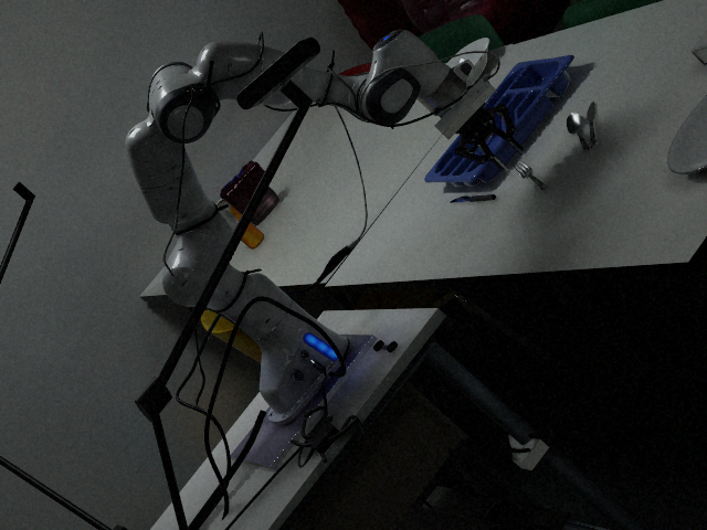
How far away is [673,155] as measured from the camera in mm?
3311

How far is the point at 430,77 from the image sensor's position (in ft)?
12.156

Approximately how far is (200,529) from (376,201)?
1.068 m

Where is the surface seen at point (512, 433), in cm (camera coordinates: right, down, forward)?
(30.6, 32.5, 376.1)

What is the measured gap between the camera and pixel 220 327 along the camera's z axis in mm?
4872

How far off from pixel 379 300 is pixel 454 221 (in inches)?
37.85

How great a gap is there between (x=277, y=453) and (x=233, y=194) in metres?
1.570

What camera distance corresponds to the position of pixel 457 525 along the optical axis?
3.867m

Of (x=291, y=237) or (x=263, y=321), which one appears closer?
(x=263, y=321)

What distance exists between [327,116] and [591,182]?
2.039 metres

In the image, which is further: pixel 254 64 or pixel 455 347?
pixel 455 347

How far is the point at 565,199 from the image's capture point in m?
3.627

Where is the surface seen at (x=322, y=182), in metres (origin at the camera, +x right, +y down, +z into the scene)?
(-0.082, -0.214, 5.068)

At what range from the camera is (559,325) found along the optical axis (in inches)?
188.00

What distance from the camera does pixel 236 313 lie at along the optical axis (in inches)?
149.37

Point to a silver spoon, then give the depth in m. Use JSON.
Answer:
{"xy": [574, 120], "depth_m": 3.857}

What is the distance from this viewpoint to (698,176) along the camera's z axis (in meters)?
3.226

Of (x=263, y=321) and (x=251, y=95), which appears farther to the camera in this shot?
(x=263, y=321)
